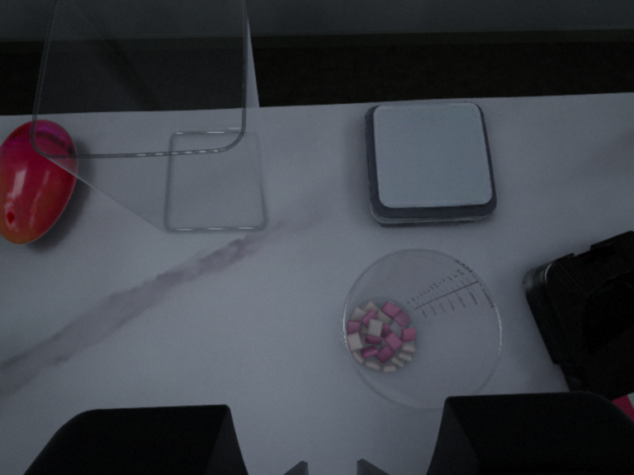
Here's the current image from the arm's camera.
**What's the offset between my fingertips and the clear holder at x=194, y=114, per axis of my own frame? Report lengths in mm. Reply in plain English.**
Estimate: 124 millimetres to the left, 112 millimetres up and 301 millimetres forward.

**does the tool need to go right to center on the clear measuring cup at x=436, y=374
(Y/N)**
Y

**gripper cam: up or down to line up with the point at x=250, y=472? Tell me briefly.**
In the picture, down.

**Robot, is the point at x=157, y=369 under 200 millimetres from your finger tips? (Y/N)**
N

**Teleop check — nudging the hand 300 millimetres forward, would it still be short of the clear measuring cup? (Y/N)**
N

**How far is the point at x=330, y=185 from the end effector fingertips? Report lengths in mm. Tell me briefly.**
Around 289 millimetres to the point at x=330, y=185.

**how far do I still have to push forward to be even with the point at x=250, y=472
Report lengths in mm. Tell me briefly.**
About 138 millimetres along the axis.

